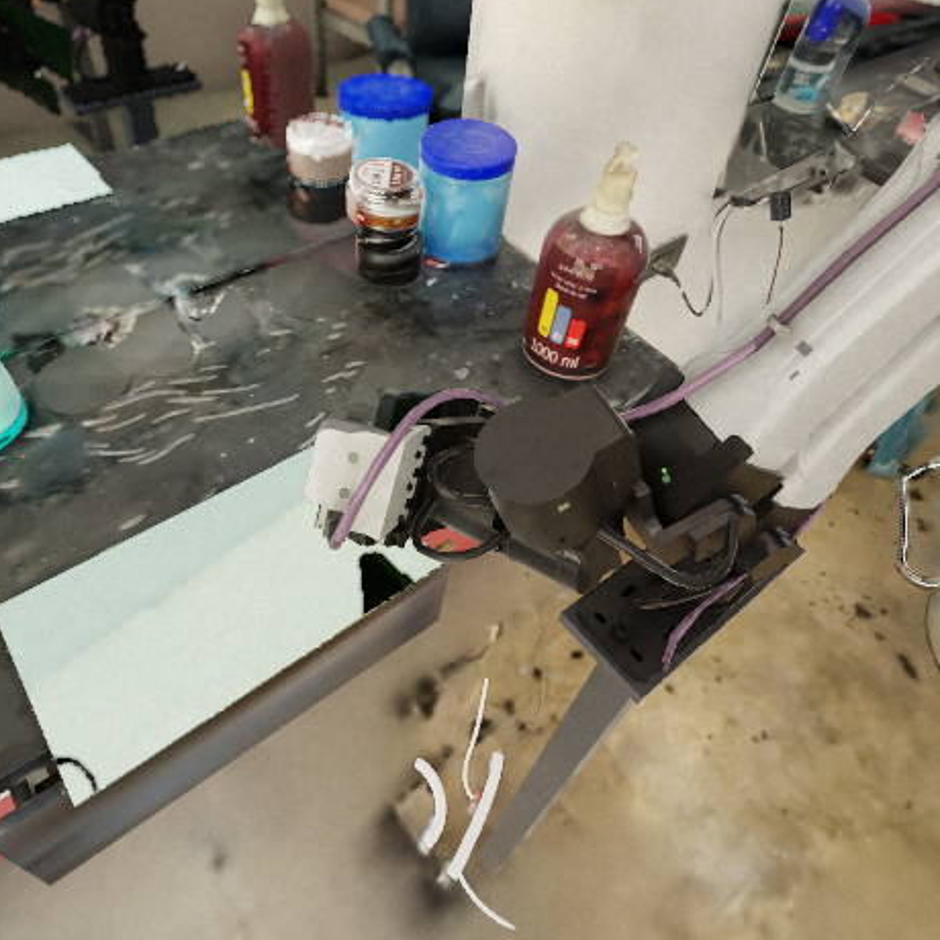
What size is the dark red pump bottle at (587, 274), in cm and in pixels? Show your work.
Physical size ~ 23.1 cm
Edge pixels: (554, 375), (632, 143)
Apparent size = sqrt((632 - 554)**2 + (375 - 143)**2) = 245 px
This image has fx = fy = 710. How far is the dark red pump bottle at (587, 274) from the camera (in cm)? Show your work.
Depth = focal length * physical size / apparent size = 710 * 23.1 / 245 = 66.9 cm
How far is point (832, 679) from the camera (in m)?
1.60
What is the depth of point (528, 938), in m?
1.24
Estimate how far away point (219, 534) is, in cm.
57.2
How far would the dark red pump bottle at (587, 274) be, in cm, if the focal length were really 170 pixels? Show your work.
Depth = focal length * physical size / apparent size = 170 * 23.1 / 245 = 16.0 cm
